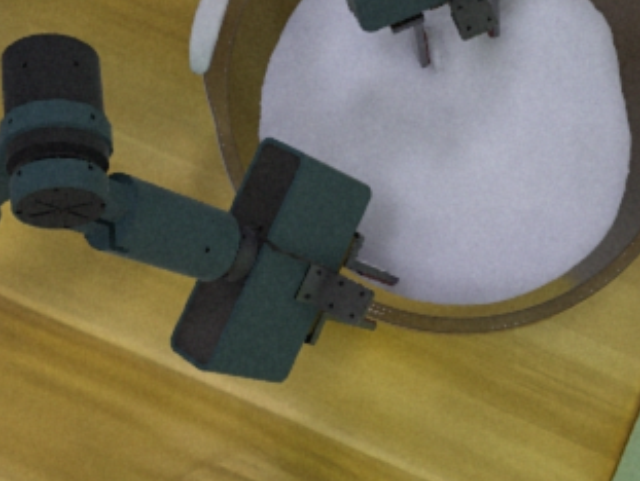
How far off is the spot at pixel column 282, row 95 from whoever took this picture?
0.878 metres.
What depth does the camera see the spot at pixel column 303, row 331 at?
0.741 metres.
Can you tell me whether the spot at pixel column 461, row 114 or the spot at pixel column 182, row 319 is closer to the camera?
The spot at pixel column 182, row 319.
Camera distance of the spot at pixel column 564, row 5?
0.858 metres.
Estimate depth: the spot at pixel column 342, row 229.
0.729 metres.
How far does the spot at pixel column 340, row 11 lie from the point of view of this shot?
0.876 metres.
